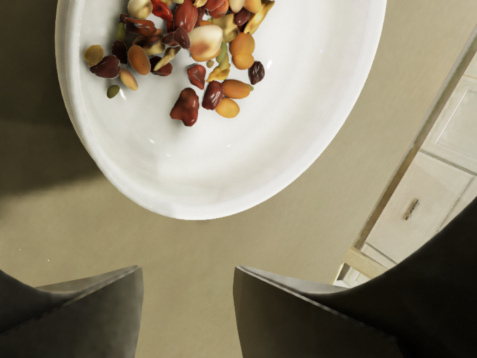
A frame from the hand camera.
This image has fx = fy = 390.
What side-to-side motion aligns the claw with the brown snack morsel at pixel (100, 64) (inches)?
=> Left by 1.6 inches
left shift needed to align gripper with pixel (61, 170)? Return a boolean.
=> True
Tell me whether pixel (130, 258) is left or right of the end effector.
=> Left
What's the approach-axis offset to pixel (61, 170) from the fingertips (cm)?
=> ~10.4 centimetres
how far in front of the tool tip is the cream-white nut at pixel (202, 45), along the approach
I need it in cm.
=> ~12.3 centimetres
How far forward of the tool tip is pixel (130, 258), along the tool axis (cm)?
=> ~12.0 centimetres
